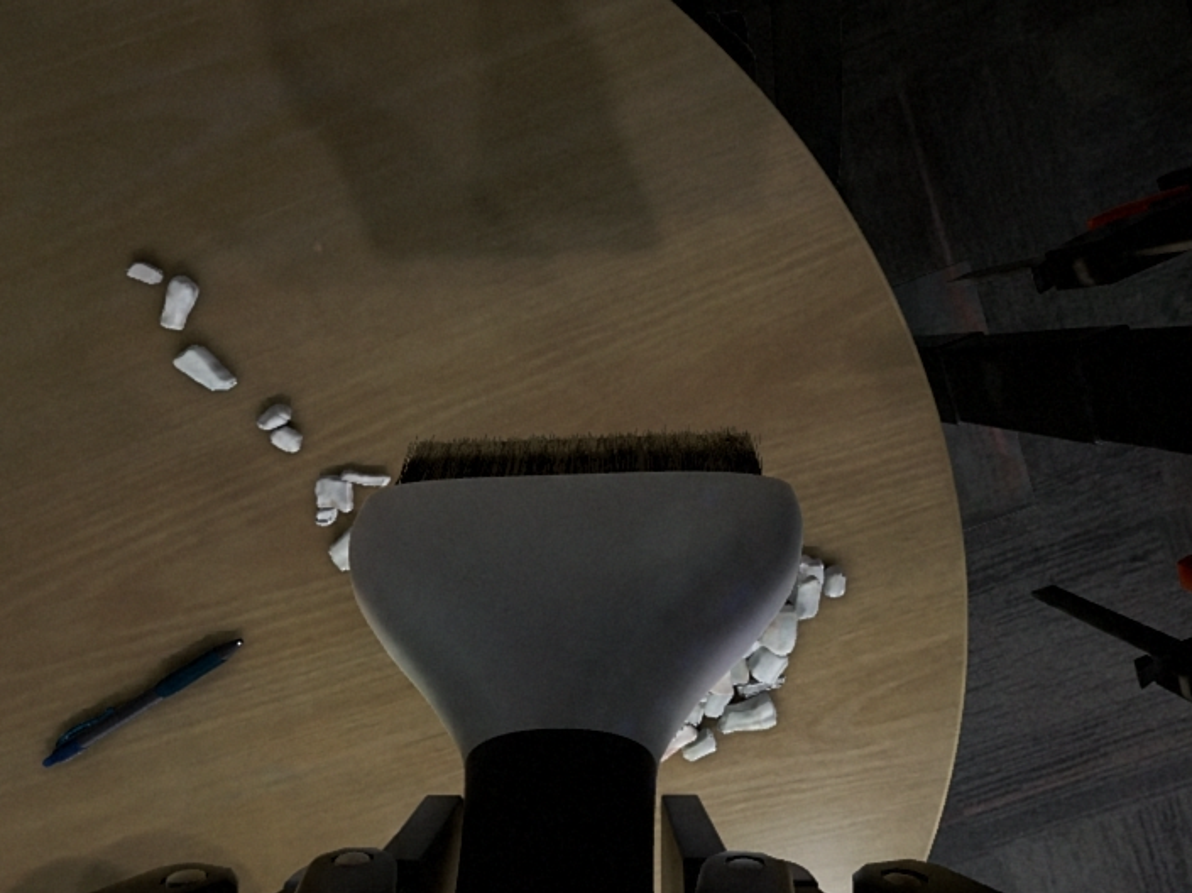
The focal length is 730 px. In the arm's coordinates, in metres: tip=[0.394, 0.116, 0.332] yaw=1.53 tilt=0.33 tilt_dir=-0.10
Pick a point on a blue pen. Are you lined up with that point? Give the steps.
Blue pen: pixel (70, 748)
Going straight down, the gripper lands at: (593, 526)
Offset right in the picture: about -0.303 m
Offset up in the picture: about -0.132 m
Picture right, in the arm's axes = (cos(yaw), sin(yaw)) = (cos(1.53), sin(1.53)) = (0.041, 0.999)
Picture up, in the arm's axes = (-sin(yaw), cos(yaw)) = (-0.999, 0.041)
Move = offset right * picture right + offset up * picture up = -0.303 * (0.041, 0.999) + (-0.132) * (-0.999, 0.041) = (0.119, -0.308) m
Target = tip + move = (0.394, 0.116) + (0.119, -0.308) = (0.513, -0.192) m
Distance to move = sqrt(0.119^2 + (-0.308)^2) = 0.330 m
Lined up (within 0.02 m)? 0.330 >= 0.02, so no
